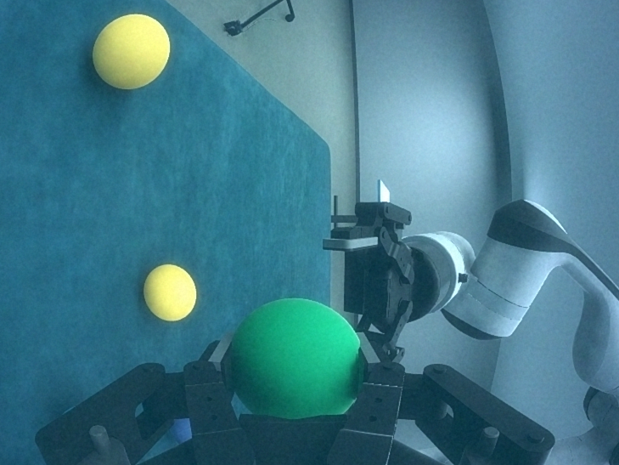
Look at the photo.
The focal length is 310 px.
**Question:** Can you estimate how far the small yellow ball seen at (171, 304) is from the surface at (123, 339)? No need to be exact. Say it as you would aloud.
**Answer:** Six centimetres

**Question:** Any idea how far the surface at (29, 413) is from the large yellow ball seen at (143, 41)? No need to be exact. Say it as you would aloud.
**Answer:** Twenty-seven centimetres

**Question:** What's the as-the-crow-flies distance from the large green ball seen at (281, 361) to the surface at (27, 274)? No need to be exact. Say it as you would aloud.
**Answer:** Eighteen centimetres

